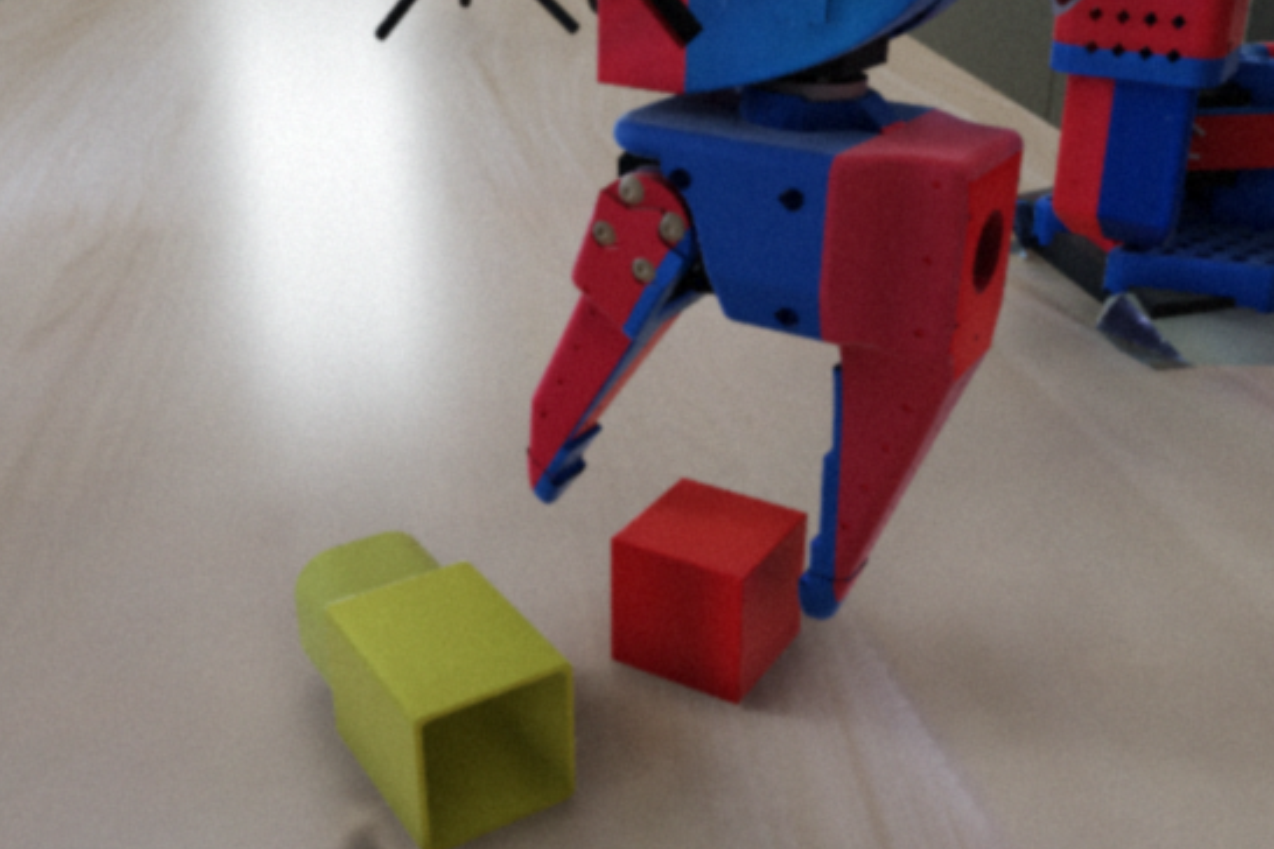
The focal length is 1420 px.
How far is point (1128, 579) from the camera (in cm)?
33.3
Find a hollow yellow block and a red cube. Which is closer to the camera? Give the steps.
Hollow yellow block: pixel (416, 672), depth ≈ 24.8 cm
Red cube: pixel (719, 544), depth ≈ 28.7 cm
Depths: 24.8 < 28.7
Answer: hollow yellow block
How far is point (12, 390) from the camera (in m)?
0.422
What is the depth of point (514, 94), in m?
0.751
